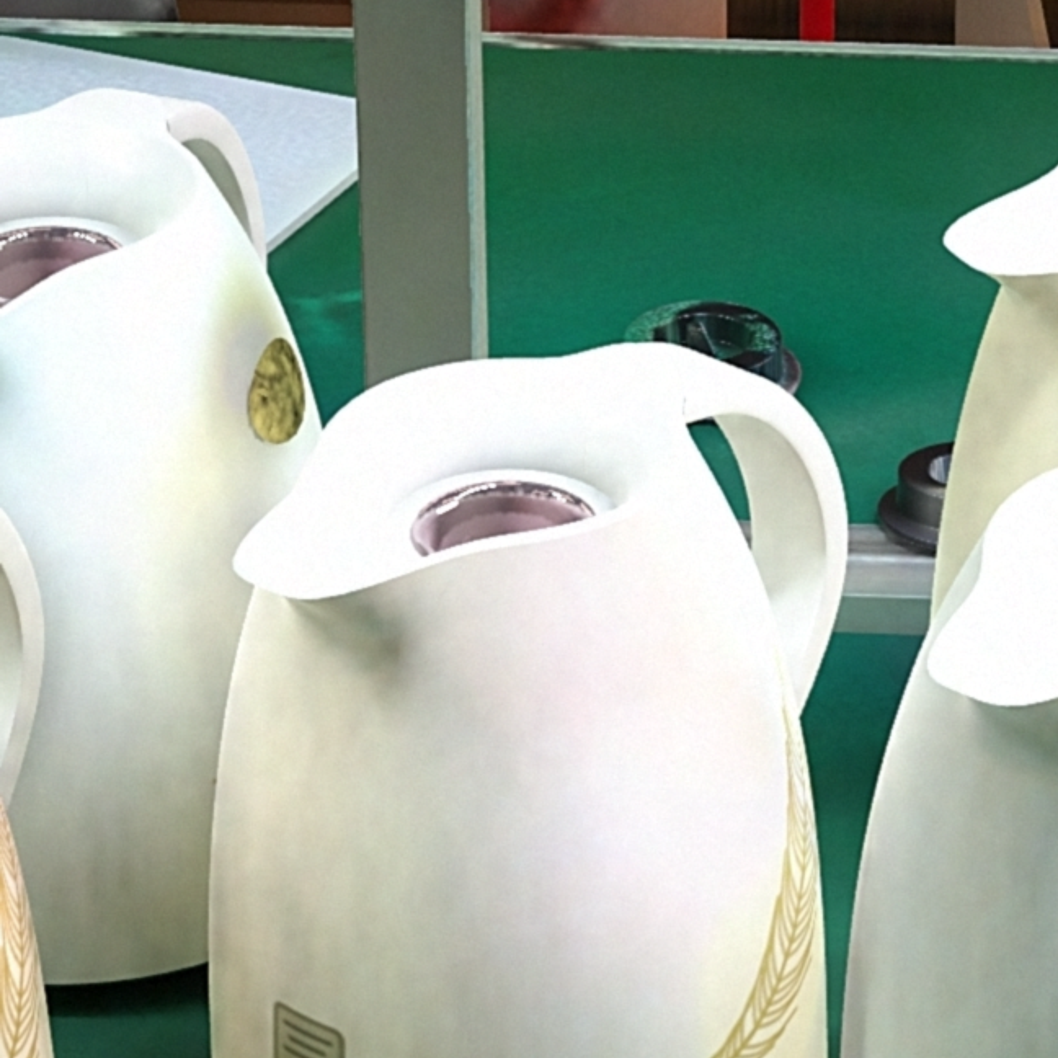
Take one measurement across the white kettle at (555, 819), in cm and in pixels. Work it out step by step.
True span ≈ 14.1 cm
Edges: (214, 808), (815, 829)
Span in pixels = √((815 - 214)² + (829 - 808)²) = 601 px
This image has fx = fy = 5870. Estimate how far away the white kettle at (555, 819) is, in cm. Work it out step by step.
Distance = focal length × true span / span in pixels = 5870 × 14.1 / 601 = 137.7 cm
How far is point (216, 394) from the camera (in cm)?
144.7
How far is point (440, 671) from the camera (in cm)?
131.6
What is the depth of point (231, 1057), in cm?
139.8
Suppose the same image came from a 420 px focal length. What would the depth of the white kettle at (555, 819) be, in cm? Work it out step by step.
Distance = focal length × true span / span in pixels = 420 × 14.1 / 601 = 9.9 cm
